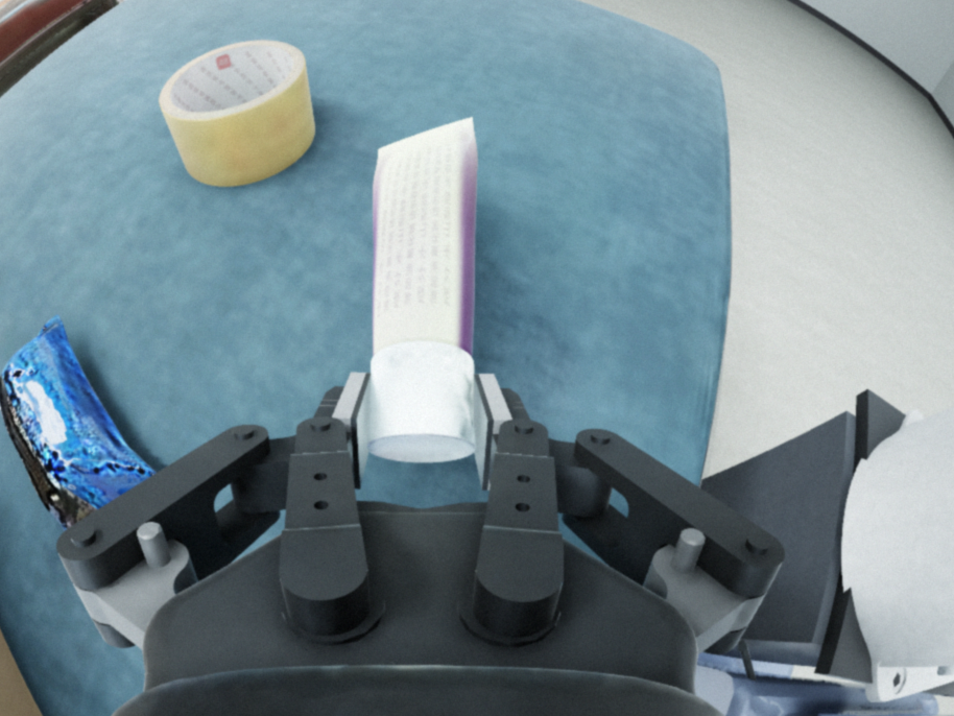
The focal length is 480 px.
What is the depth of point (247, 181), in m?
0.259
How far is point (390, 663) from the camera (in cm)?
5.2
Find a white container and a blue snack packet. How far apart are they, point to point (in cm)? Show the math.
White container: pixel (437, 304), depth ≈ 15.3 cm
Blue snack packet: pixel (48, 411), depth ≈ 16.0 cm
Difference across the image ≈ 17.0 cm
Depth difference = 16.0 - 15.3 = 0.7 cm
Distance = sqrt(difference across the image^2 + depth difference^2) = sqrt(17.0^2 + 0.7^2) = 17.0 cm
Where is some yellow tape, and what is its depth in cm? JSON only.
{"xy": [245, 121], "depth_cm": 22.3}
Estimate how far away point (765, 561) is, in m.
0.062
